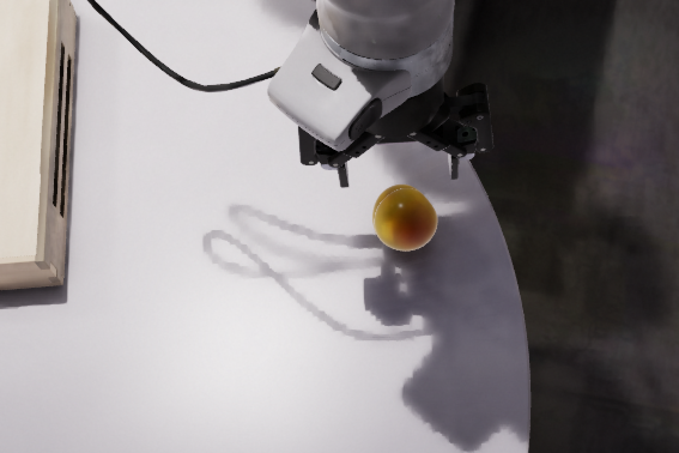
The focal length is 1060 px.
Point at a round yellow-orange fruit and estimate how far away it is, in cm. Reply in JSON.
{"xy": [416, 223], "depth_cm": 92.2}
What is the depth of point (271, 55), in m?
1.05
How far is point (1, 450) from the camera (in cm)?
89.2
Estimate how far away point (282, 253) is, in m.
0.97
